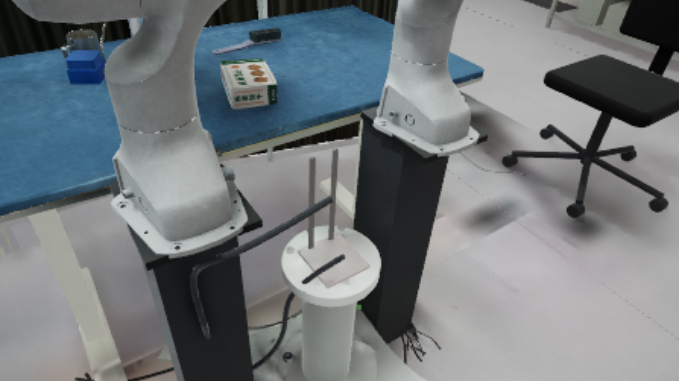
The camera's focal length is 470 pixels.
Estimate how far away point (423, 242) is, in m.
1.170
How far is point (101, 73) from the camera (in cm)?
105.0
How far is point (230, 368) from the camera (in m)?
0.982
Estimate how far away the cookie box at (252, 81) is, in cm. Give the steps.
Actual size ≈ 11.2 cm
Edge pixels: (223, 86), (274, 78)
Size in the image = √((274 - 223)² + (86 - 78)²) = 52 px
Depth = focal length × actual size / size in the image = 470 × 11.2 / 52 = 101.2 cm
